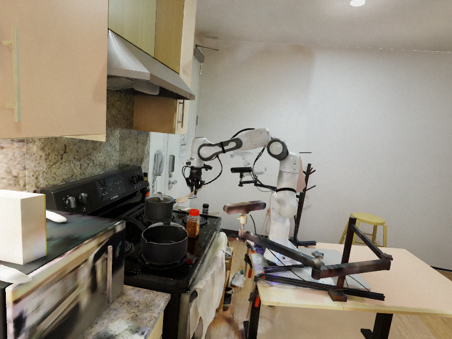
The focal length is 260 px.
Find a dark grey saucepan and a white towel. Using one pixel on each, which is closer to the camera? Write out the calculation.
Dark grey saucepan: pixel (161, 214), depth ≈ 154.0 cm
White towel: pixel (209, 290), depth ≈ 116.0 cm
Compare the depths: 116.0 < 154.0
Closer to the camera: white towel
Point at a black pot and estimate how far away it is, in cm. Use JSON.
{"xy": [172, 246], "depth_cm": 108.6}
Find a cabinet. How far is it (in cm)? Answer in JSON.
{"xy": [186, 60], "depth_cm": 173.8}
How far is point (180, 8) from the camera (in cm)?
152.1
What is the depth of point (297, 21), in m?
2.460
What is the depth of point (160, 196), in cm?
157.4
